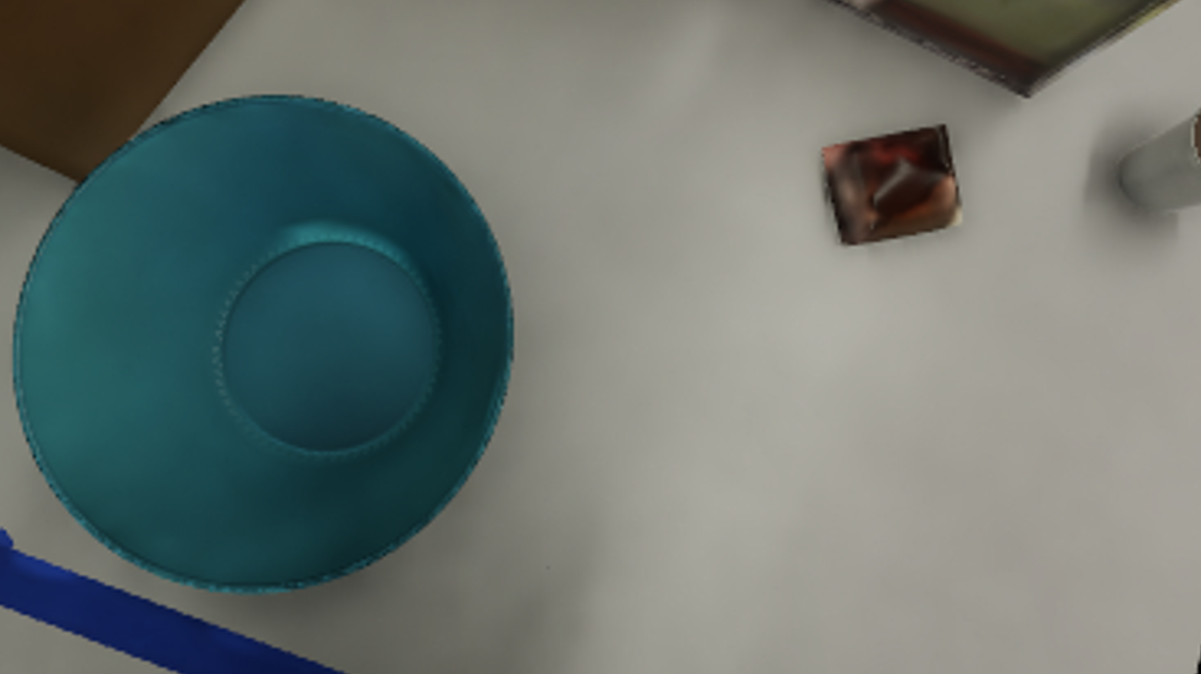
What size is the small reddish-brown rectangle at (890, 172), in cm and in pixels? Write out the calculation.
Physical size ≈ 4.6 cm
Opposite edges: (883, 134), (903, 238)
Apparent size = sqrt((903 - 883)^2 + (238 - 134)^2) = 106 px
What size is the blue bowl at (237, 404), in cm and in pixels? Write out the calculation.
Physical size ≈ 17.9 cm
Opposite edges: (82, 526), (445, 163)
Apparent size = sqrt((445 - 82)^2 + (526 - 163)^2) = 513 px
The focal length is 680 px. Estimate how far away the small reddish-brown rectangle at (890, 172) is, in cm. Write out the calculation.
Depth = focal length * physical size / apparent size = 680 * 4.6 / 106 = 29.5 cm
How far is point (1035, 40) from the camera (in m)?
0.28
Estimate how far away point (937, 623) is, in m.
0.29
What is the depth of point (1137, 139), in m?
0.31
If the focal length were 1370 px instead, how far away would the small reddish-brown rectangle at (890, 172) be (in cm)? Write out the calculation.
Depth = focal length * physical size / apparent size = 1370 * 4.6 / 106 = 59.5 cm
